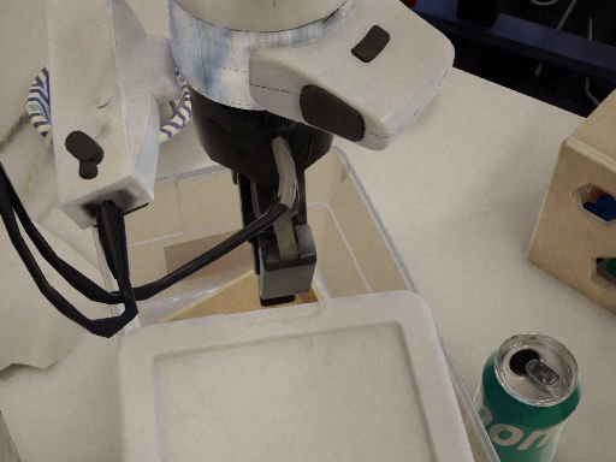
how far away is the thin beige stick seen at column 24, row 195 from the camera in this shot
34 in
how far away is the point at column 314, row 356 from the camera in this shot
25 in
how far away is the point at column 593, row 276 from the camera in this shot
33 in
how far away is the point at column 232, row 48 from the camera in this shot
17 in
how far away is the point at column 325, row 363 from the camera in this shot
25 in
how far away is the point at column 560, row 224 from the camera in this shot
32 in
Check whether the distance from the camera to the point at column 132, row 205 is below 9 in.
no
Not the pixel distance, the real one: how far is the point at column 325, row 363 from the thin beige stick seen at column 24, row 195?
14 in
